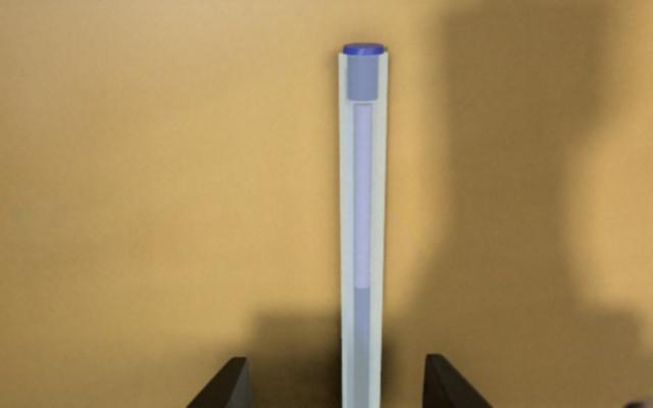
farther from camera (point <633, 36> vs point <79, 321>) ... point <79, 321>
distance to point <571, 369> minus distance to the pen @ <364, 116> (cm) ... 3
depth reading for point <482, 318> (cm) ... 12
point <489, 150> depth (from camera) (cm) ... 10
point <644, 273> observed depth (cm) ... 11
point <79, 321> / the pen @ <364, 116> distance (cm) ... 8
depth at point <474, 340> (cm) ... 12
